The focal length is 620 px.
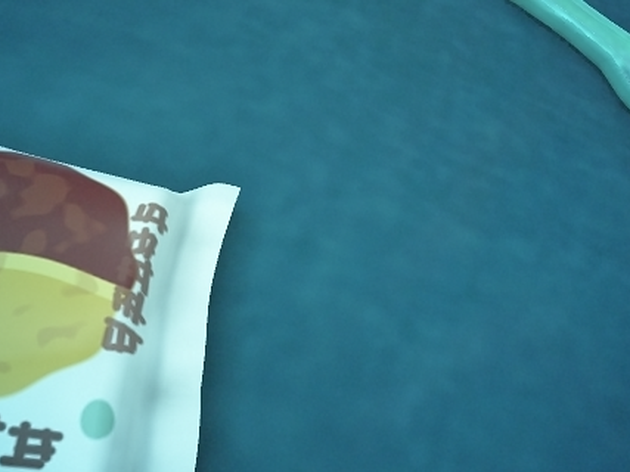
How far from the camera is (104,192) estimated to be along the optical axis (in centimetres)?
13.1

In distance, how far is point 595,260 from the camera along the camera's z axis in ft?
0.638

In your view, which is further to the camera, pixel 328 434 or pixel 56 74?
pixel 56 74

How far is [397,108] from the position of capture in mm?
200

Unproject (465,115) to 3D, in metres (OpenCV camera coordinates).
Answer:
(0.050, -0.040, 0.207)

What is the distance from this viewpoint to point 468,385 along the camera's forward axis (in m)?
0.162

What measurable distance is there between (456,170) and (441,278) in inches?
1.54

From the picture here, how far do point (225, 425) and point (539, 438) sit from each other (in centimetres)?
8.2

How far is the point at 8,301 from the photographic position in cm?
11.4

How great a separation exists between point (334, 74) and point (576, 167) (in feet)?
0.287

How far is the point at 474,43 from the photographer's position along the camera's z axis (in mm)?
225

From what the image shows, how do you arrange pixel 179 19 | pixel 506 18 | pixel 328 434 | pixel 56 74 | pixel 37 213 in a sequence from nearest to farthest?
pixel 37 213
pixel 328 434
pixel 56 74
pixel 179 19
pixel 506 18

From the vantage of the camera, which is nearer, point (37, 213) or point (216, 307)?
point (37, 213)

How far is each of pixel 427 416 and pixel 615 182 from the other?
0.372 ft

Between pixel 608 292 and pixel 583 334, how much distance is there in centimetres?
1.9

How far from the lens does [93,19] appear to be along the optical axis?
0.594 feet

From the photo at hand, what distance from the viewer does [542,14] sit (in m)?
0.237

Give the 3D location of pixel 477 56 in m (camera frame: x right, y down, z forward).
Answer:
(0.058, -0.064, 0.222)

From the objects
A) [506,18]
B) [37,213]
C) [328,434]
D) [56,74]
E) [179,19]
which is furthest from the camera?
[506,18]

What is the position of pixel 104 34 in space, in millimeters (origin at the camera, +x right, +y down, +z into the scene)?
(-62, -60, 180)

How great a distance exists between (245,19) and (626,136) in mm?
141

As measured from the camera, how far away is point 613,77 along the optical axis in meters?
0.232
